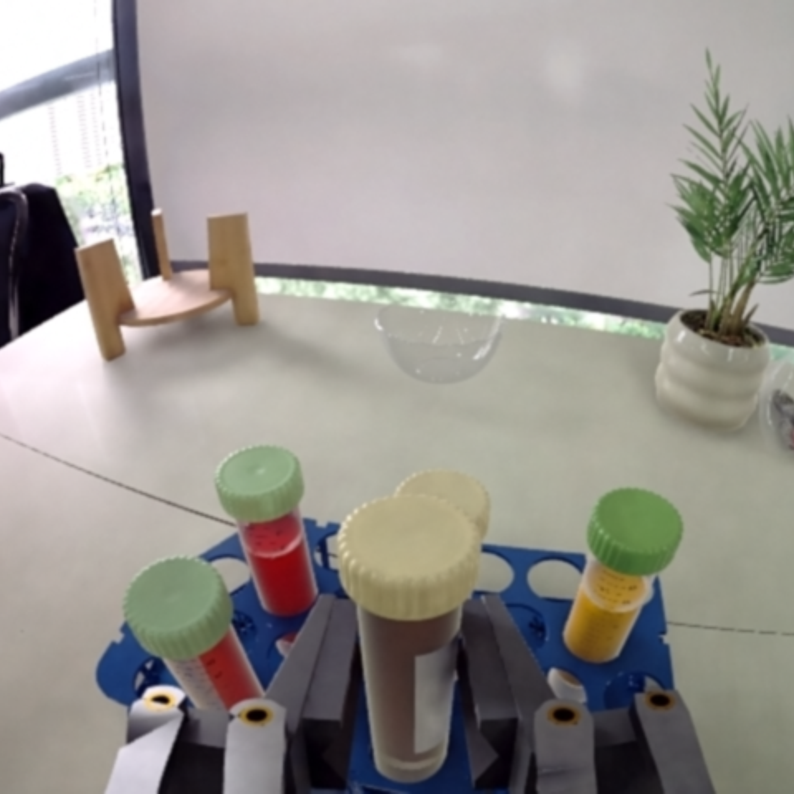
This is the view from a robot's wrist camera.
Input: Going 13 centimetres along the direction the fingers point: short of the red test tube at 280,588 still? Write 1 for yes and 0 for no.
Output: 0
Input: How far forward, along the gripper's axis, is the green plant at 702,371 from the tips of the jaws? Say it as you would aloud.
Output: twenty-six centimetres
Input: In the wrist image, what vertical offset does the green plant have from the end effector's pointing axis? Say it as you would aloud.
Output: up by seven centimetres
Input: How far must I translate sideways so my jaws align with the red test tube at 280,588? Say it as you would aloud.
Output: left by five centimetres
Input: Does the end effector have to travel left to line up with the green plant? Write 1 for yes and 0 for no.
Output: 0
